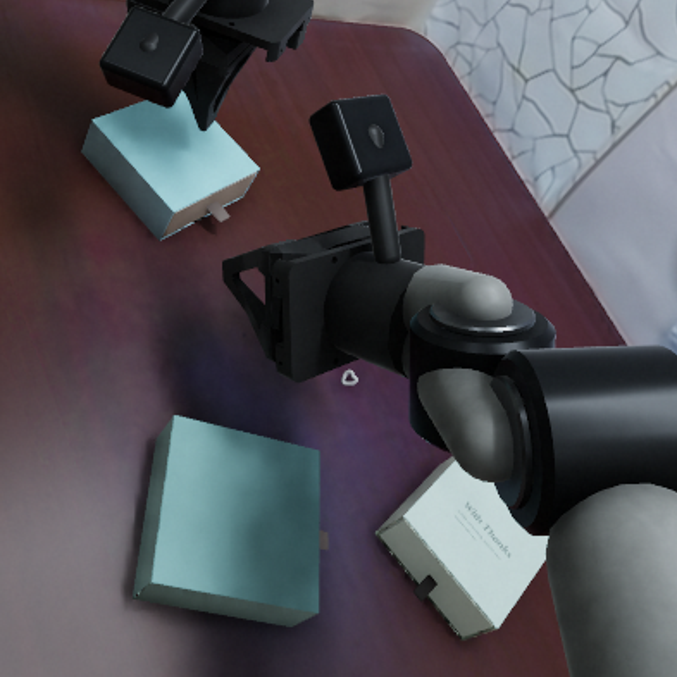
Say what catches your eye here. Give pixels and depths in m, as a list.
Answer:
- light blue jewelry box (257, 500): 0.439 m

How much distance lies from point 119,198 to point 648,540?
1.375ft

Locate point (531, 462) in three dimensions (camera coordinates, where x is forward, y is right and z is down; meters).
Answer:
(0.265, 0.062, 0.039)

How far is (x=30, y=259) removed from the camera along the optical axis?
1.579ft

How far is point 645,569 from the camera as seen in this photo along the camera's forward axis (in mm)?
238

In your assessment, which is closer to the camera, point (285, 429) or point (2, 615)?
point (2, 615)

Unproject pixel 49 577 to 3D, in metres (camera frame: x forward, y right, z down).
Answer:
(0.399, -0.150, 0.123)

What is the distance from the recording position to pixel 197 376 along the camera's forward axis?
50.0cm

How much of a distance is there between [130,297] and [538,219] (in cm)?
44.0

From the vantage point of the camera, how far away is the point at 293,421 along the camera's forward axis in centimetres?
52.0

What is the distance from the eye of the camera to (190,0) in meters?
0.400

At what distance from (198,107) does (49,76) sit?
160 millimetres

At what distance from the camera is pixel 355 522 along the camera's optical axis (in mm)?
505

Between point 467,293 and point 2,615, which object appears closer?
point 467,293

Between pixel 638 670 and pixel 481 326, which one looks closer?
pixel 638 670

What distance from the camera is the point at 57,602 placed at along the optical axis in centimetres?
39.6

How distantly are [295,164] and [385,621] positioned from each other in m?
0.362

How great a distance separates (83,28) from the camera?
2.004 ft
